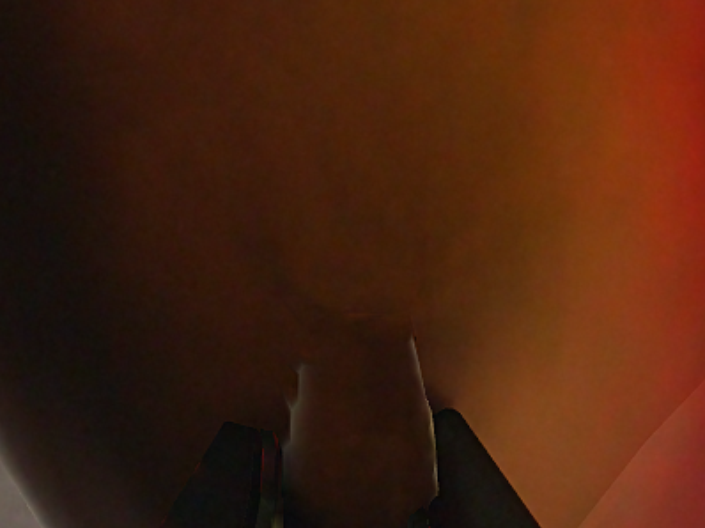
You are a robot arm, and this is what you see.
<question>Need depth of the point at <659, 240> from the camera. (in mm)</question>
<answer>~111 millimeters</answer>
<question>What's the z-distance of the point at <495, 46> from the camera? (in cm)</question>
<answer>~9.8 centimeters</answer>
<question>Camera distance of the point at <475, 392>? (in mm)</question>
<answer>~99 millimeters</answer>
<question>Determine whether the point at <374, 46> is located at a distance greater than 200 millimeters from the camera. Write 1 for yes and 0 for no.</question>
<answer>0</answer>
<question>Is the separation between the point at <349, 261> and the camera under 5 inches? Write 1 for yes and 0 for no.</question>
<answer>1</answer>
